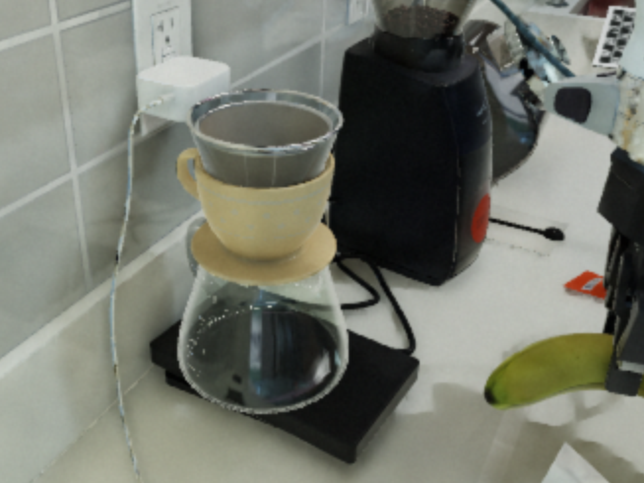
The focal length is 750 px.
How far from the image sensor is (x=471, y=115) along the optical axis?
71.9cm

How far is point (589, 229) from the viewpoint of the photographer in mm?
899

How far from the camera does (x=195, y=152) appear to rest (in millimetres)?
557

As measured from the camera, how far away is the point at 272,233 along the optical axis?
1.695 feet

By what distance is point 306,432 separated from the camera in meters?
0.574

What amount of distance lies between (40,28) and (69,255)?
16.5 cm

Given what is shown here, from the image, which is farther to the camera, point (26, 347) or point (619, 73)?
point (26, 347)

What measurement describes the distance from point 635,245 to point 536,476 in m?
0.187

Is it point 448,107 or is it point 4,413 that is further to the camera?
point 448,107

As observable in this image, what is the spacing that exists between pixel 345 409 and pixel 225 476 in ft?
0.335

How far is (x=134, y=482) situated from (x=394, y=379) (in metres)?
0.215

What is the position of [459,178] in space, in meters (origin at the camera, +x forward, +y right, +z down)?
(0.729, 0.132, -0.061)

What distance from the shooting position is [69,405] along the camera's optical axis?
0.562 meters

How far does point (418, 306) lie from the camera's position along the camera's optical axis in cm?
75.3

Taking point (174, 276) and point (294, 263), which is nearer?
point (294, 263)

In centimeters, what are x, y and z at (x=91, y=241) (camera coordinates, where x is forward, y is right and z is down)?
(55.4, -17.2, 0.0)

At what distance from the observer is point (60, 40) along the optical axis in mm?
470
